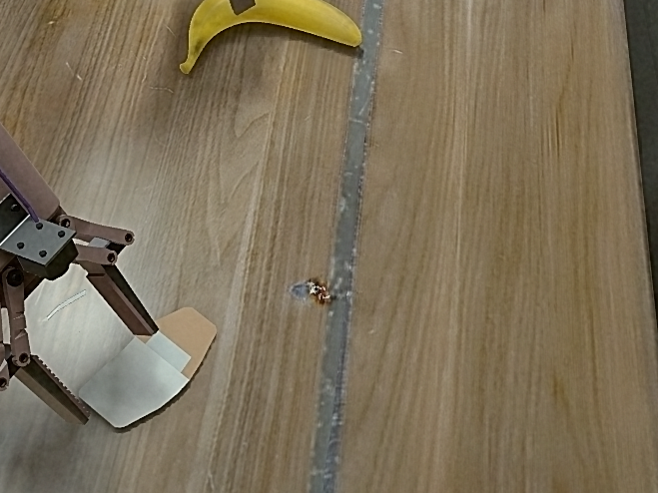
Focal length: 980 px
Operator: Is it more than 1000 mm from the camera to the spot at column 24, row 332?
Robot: No.
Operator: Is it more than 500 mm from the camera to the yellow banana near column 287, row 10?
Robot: Yes.
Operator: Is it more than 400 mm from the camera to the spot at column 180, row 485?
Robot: Yes.
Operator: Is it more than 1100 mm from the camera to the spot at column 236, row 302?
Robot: No.
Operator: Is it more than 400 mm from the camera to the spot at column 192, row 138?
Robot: Yes.
